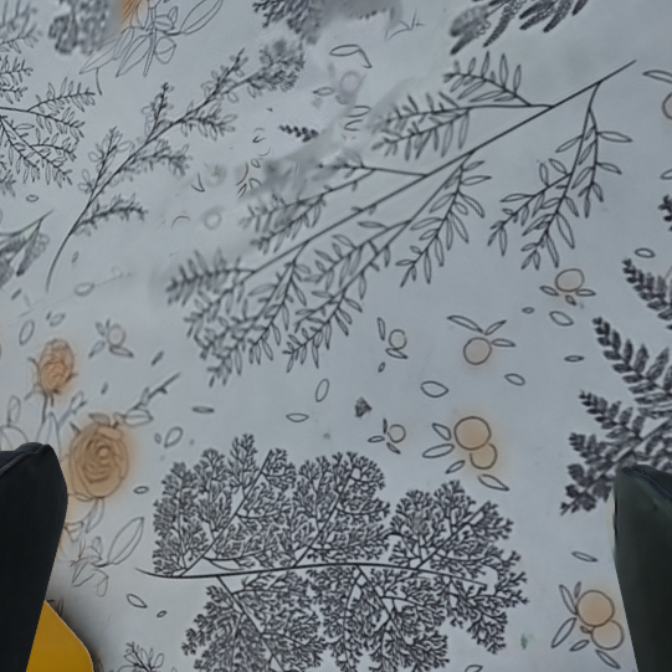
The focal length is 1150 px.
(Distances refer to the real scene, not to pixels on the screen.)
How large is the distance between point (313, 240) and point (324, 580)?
108mm

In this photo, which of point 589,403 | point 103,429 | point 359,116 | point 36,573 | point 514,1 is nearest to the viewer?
point 36,573

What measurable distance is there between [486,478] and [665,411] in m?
0.06

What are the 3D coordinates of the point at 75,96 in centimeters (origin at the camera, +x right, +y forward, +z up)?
(-9.6, 42.9, 8.9)

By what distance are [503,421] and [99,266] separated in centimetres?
16.5

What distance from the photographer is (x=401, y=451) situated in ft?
1.14

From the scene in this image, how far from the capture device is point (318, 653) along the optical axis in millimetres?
355

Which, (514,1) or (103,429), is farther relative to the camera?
(103,429)

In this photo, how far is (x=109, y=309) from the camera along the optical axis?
41.0 cm

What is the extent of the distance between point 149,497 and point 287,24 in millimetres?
166

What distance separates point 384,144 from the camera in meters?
0.36

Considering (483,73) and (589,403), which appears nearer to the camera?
(589,403)

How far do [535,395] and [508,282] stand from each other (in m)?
0.03

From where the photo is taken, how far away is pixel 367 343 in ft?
1.17

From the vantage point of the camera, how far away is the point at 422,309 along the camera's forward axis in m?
0.35

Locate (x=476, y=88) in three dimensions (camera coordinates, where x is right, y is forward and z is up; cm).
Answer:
(4.2, 34.7, 7.5)

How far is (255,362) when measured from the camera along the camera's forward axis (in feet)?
1.24

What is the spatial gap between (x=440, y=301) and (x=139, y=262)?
0.12 metres

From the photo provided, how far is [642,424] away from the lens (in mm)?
312

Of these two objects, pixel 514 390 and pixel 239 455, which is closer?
pixel 514 390

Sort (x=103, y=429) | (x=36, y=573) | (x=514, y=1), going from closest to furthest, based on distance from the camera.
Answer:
(x=36, y=573)
(x=514, y=1)
(x=103, y=429)

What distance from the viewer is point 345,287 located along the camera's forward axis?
1.191 feet

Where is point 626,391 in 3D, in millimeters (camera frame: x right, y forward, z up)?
(80, 315, -15)
